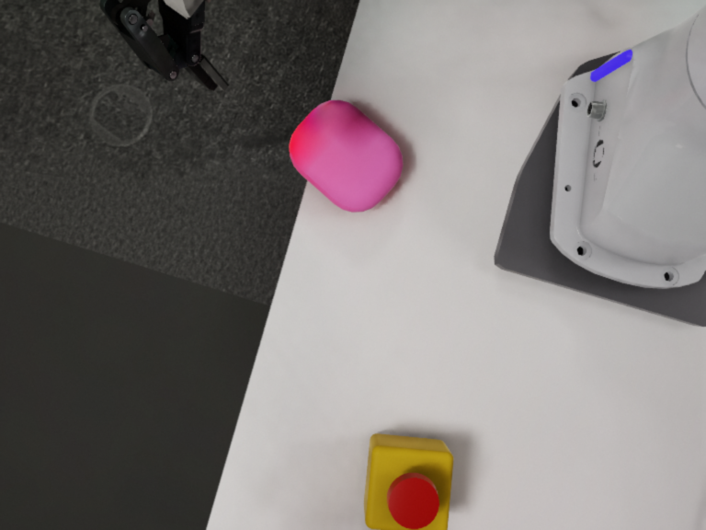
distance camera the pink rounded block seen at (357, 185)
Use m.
About 0.541 m.
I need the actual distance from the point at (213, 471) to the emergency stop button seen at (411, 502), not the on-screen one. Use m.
About 0.926 m.
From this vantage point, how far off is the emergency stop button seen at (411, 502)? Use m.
About 0.480 m.
